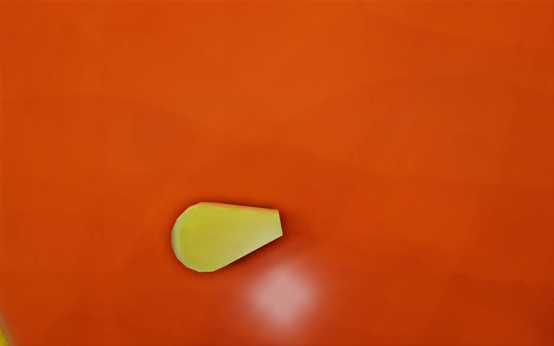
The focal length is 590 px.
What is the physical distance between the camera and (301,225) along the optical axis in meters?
0.102

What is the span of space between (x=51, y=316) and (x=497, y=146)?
8.2cm

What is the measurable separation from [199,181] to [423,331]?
4.7 cm

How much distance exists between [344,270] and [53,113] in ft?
0.184

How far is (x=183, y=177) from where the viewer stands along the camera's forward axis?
0.101 meters

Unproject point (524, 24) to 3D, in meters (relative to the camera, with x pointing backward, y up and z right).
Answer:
(-0.099, 0.025, 0.041)

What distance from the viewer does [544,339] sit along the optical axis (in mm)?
104

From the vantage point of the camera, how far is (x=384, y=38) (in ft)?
0.324

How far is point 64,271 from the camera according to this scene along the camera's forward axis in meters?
0.102

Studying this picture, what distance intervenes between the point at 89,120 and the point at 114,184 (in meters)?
0.012

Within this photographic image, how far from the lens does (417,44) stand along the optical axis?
0.325ft

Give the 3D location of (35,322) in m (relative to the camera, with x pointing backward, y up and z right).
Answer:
(-0.103, -0.026, -0.042)

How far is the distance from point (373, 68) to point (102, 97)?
4.6cm

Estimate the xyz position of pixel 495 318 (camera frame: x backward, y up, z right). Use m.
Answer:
(-0.104, -0.026, 0.038)

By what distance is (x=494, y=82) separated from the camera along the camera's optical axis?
10.0cm

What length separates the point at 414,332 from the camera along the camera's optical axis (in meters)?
0.104

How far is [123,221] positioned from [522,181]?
0.069 m

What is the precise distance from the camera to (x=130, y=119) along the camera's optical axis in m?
0.100
